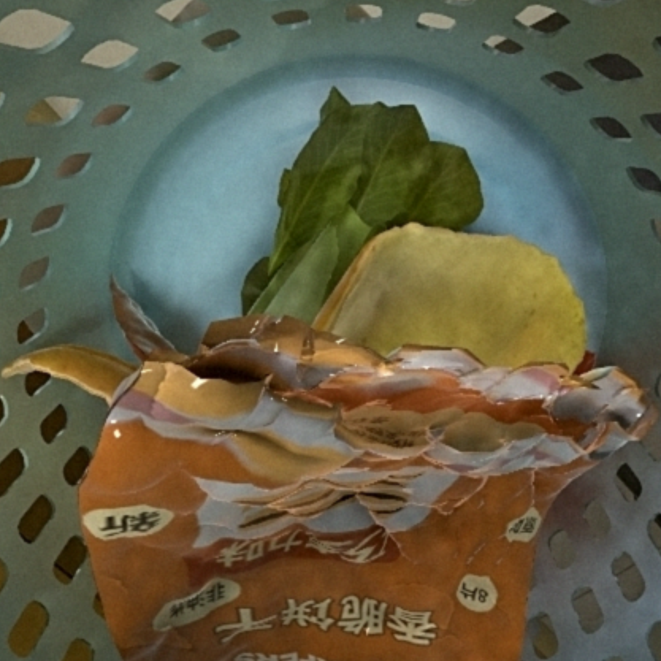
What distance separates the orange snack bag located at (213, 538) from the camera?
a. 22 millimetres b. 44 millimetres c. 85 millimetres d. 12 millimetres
c.
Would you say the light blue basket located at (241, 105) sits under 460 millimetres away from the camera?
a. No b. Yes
b.
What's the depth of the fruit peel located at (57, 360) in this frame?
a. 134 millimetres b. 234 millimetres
a.
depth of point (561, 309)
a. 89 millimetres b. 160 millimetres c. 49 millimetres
b.
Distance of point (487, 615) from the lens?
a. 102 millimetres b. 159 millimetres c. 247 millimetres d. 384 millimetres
a.
